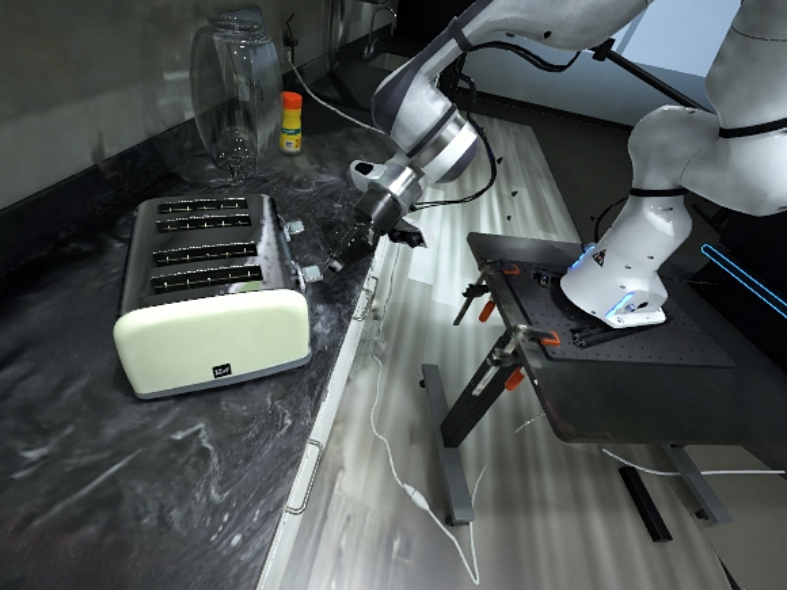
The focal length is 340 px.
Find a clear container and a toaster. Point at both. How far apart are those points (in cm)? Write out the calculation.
Clear container: pixel (231, 80), depth ≈ 77.0 cm
Toaster: pixel (181, 261), depth ≈ 47.8 cm
Difference across the image ≈ 41.1 cm
Depth difference = 77.0 − 47.8 = 29.2 cm
Distance = √(difference across the image² + depth difference²) = √(41.1² + 29.2²) = 50.4 cm
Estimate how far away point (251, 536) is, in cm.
39.0
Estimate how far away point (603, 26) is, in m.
0.38
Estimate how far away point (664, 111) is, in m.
0.59
